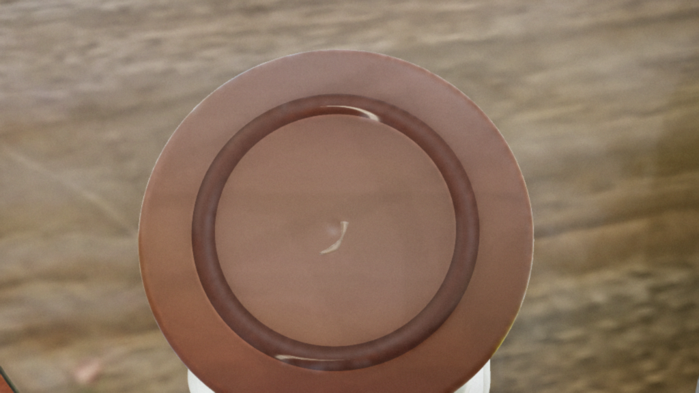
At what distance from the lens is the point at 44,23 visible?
21.6 centimetres

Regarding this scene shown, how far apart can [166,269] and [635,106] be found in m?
0.154

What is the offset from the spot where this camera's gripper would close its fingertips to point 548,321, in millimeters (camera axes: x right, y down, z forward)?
(48, 12, 101)

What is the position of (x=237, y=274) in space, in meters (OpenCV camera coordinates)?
(-0.012, 0.009, 0.089)

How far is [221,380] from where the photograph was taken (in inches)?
3.39

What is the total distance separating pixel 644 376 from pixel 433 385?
122mm

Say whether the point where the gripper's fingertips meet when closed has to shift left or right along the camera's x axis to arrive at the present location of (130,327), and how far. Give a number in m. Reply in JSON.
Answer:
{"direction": "left", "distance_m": 0.052}

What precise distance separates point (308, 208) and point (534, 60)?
0.449ft

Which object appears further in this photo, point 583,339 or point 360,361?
point 583,339

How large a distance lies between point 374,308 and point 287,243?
0.040 feet

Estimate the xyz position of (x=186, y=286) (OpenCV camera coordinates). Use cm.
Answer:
(-1.8, 1.0, 8.9)

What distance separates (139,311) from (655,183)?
0.430ft

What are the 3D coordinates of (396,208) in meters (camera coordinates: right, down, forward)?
(0.005, 0.001, 0.091)

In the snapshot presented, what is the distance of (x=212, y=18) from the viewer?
0.709 ft

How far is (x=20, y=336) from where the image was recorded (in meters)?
0.194

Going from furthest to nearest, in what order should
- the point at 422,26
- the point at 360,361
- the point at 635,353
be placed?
the point at 422,26, the point at 635,353, the point at 360,361

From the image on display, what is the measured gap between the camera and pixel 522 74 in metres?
0.211

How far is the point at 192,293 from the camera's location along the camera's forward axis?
89 mm

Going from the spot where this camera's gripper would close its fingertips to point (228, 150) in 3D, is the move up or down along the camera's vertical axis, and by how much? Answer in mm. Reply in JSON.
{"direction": "up", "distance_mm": 24}

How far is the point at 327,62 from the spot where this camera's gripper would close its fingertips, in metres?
0.035

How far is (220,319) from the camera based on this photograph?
88 mm

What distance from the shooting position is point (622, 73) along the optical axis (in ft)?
0.691

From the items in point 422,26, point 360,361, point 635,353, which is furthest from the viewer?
point 422,26

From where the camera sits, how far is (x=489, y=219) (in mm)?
91

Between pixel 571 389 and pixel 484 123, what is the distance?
11.5cm

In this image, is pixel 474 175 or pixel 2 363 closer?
pixel 474 175

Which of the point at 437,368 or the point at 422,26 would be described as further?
the point at 422,26
